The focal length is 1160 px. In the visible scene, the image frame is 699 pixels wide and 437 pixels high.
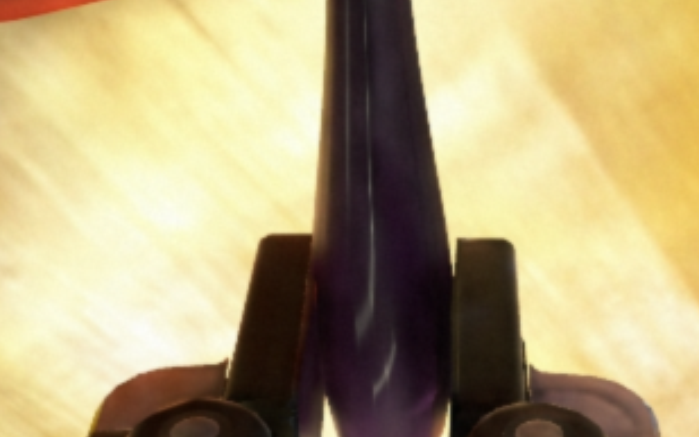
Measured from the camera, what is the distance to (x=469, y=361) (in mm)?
107

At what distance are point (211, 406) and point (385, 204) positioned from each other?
26mm

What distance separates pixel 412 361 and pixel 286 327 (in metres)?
0.017

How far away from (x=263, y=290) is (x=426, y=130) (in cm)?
2.6

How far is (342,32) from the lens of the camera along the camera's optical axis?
0.099 metres

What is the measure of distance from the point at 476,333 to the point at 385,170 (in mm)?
19

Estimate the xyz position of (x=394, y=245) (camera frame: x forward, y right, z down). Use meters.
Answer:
(0.112, 0.004, 0.003)

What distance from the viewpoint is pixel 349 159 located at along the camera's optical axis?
0.107 m

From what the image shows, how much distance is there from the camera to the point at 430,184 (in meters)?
0.112

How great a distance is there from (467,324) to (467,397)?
0.013 m

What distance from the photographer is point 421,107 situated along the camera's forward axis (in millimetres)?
107

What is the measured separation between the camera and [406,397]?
127mm

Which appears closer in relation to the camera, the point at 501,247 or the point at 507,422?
the point at 507,422

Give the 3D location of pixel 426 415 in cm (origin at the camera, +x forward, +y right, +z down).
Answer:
(13.1, 0.9, 2.2)

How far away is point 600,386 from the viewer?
10.8 cm

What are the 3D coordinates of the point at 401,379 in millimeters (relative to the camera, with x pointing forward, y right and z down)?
(124, 6, 17)

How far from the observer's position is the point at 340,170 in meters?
0.108

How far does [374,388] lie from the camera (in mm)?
125
